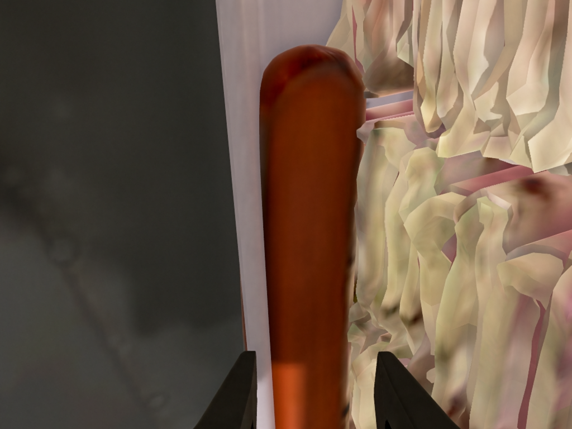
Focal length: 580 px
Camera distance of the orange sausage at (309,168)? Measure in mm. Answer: ~140 mm
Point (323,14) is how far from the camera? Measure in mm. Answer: ~152 mm
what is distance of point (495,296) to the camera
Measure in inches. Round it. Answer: ~4 in
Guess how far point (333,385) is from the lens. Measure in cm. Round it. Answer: ~17 cm
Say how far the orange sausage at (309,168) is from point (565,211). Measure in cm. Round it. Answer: ~6 cm
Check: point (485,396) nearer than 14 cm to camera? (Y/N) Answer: Y
